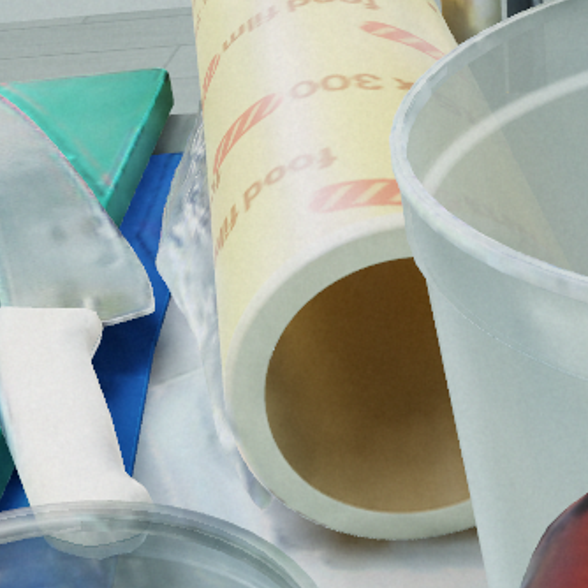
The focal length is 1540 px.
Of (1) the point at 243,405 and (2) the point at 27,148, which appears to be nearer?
(1) the point at 243,405

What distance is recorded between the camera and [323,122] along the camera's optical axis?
0.463m

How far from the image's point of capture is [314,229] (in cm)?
40.8

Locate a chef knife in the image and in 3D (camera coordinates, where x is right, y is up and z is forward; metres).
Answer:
[64,277], at (-0.084, 0.006, 0.566)

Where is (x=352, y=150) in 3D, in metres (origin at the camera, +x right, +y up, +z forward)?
(0.016, 0.040, 0.439)

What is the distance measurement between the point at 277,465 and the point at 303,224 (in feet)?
0.223

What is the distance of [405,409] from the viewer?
0.487 meters

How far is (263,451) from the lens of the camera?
0.426 m

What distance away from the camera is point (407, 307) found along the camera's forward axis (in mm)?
541

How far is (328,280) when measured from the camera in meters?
0.403

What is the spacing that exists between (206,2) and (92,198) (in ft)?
0.312

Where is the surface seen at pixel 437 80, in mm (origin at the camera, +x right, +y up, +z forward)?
(31, 46, 342)

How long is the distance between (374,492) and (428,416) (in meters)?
0.043

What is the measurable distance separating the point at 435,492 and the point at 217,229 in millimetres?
107

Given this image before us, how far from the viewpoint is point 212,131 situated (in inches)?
21.54

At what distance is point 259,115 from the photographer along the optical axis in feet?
1.631
